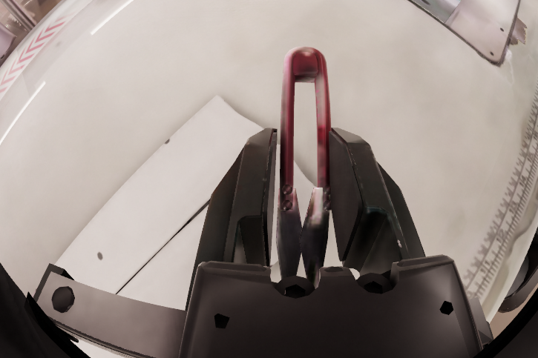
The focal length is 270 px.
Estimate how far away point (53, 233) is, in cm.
13.9
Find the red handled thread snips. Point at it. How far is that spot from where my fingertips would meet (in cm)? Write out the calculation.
Where the fingertips would meet: at (304, 132), depth ≈ 11.0 cm
Red handled thread snips: at (314, 230), depth ≈ 9.3 cm
Forward = object depth - fingertip depth = 9.3 - 11.0 = -1.7 cm
Right of the fingertips ≈ 0.3 cm
Down from the fingertips ≈ 3.5 cm
Total distance = √(forward² + right² + down²) = √((-1.7)² + 0.3² + 3.5²) = 3.9 cm
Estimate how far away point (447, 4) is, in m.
0.21
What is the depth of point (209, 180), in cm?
14.8
